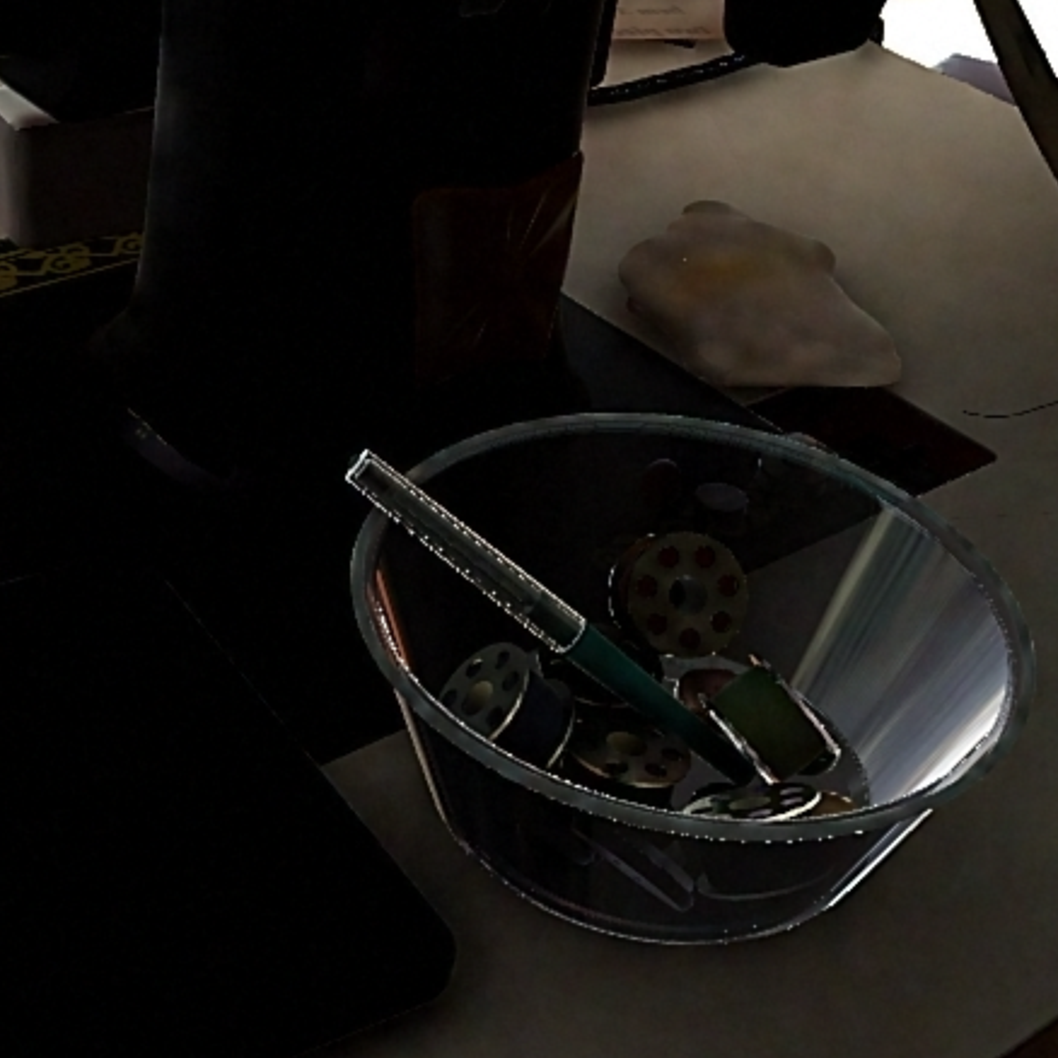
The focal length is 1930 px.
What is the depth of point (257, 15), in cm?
32.2
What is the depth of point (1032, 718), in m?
0.33
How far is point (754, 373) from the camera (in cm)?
40.5
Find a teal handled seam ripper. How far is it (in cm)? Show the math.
Location: (692, 728)
Endpoints: (576, 640), (755, 774)
Span in the image = √((755 − 576)² + (774 − 640)²) = 224 px
Actual span ≈ 3.6 cm
Depth = focal length × actual span / span in the image = 1930 × 3.6 / 224 = 31.0 cm
